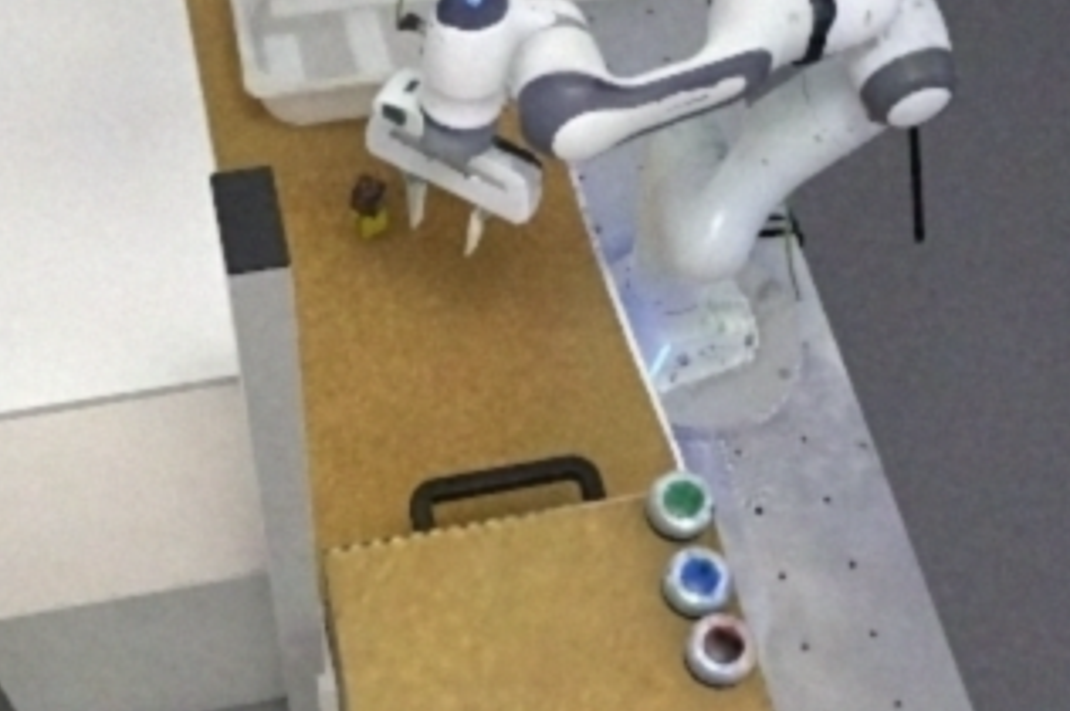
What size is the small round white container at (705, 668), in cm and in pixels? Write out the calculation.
Physical size ≈ 7.3 cm
Edge pixels: (694, 677), (744, 626)
Size in the image = √((744 - 694)² + (677 - 626)²) = 71 px
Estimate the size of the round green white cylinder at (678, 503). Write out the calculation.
Physical size ≈ 7.4 cm
Edge pixels: (678, 471), (678, 540)
Size in the image = 540 - 471 = 69 px
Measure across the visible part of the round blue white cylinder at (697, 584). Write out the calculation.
Physical size ≈ 7.5 cm
Edge pixels: (660, 584), (733, 584)
Size in the image = 733 - 660 = 73 px
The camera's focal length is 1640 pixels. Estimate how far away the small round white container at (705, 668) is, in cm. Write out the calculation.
Depth = focal length · physical size / size in the image = 1640 · 7.3 / 71 = 168.6 cm
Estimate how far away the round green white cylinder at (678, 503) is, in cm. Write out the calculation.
Depth = focal length · physical size / size in the image = 1640 · 7.4 / 69 = 175.9 cm
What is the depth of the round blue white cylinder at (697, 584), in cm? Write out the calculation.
Depth = focal length · physical size / size in the image = 1640 · 7.5 / 73 = 168.5 cm
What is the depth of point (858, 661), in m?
2.12
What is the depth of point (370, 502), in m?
1.97
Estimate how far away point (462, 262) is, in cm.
212.6
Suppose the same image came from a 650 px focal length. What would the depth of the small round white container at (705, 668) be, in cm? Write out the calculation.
Depth = focal length · physical size / size in the image = 650 · 7.3 / 71 = 66.8 cm
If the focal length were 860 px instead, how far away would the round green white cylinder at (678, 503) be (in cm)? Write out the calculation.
Depth = focal length · physical size / size in the image = 860 · 7.4 / 69 = 92.2 cm
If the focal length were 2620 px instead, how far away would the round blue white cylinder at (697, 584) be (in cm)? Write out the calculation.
Depth = focal length · physical size / size in the image = 2620 · 7.5 / 73 = 269.2 cm
